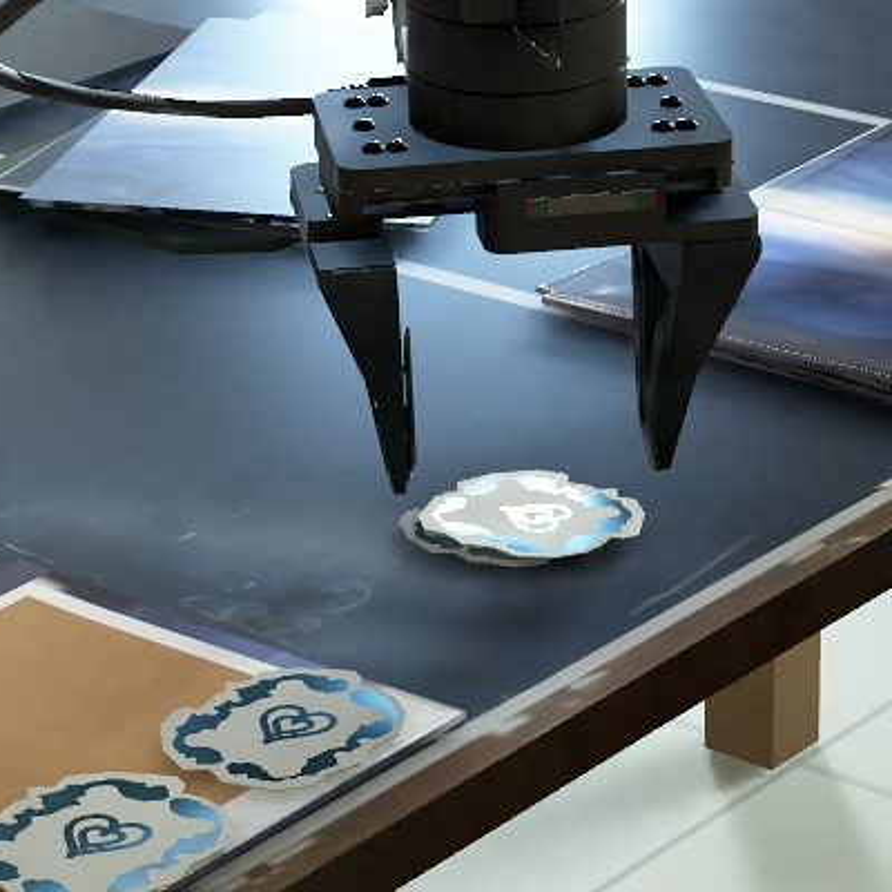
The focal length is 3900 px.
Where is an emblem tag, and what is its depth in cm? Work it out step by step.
Position in the image: (574, 522)
Opposite edges: (419, 514), (644, 514)
Apparent span = 644 − 419 = 225 px
Real span ≈ 6.1 cm
Distance from the camera = focal length × real span ÷ apparent span = 3900 × 6.1 ÷ 225 = 105.7 cm
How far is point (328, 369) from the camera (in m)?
1.18
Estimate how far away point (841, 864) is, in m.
2.21
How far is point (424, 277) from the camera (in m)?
1.25
